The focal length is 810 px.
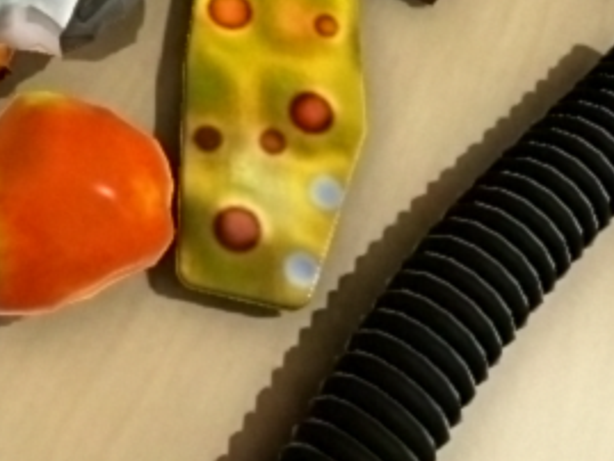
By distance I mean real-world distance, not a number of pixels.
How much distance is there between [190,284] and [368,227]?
4.4 cm

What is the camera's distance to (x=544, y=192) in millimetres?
164

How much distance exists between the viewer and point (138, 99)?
0.17m

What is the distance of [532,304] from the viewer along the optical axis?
164 mm

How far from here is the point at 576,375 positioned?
0.18 metres

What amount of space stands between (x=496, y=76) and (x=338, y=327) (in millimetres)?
76

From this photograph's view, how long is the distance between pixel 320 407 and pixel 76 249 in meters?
0.05

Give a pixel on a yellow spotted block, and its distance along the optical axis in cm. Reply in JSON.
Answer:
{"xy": [275, 190], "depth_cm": 16.3}

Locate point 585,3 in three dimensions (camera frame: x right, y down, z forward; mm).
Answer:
(71, -58, 213)

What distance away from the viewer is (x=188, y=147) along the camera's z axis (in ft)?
0.53

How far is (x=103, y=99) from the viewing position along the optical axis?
16.8 cm

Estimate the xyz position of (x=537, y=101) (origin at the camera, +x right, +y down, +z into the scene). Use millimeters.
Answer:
(55, -31, 199)

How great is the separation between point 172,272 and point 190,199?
0.60 inches

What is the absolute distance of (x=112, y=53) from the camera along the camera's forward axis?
0.17m

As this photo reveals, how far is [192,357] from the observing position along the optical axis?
15.6 cm
